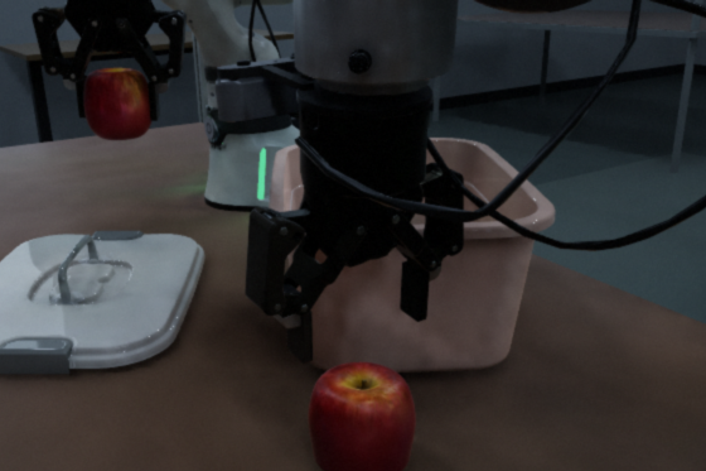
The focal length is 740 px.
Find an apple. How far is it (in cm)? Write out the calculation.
Location: (373, 400)
Edges: (309, 423), (415, 423)
Apparent size = 415 - 309 = 106 px
Physical size ~ 7.3 cm
Depth = focal length * physical size / apparent size = 740 * 7.3 / 106 = 51.0 cm
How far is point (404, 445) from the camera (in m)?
0.50
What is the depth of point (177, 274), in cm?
83.0
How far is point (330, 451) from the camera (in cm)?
50.0
